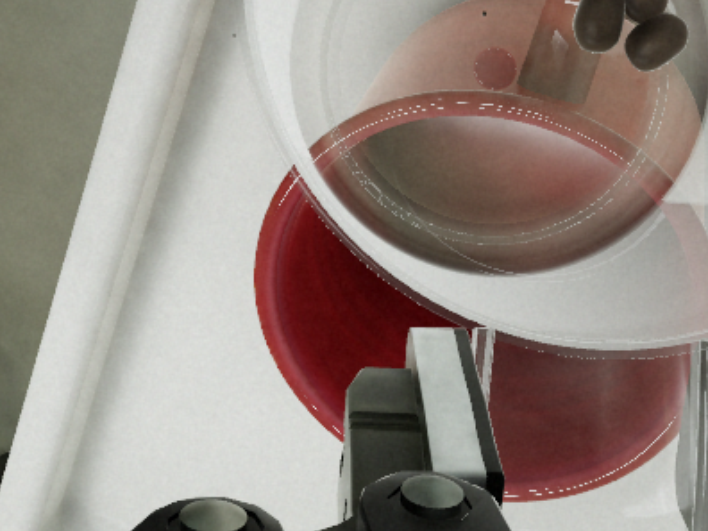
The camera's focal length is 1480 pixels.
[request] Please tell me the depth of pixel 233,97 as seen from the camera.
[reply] 368 mm
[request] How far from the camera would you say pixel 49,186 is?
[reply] 1277 mm
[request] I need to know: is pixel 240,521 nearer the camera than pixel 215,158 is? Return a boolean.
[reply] true
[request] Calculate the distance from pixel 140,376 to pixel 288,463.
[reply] 49 mm
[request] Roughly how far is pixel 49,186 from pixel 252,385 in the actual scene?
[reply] 906 mm
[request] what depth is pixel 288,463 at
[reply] 419 mm
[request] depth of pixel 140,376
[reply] 417 mm
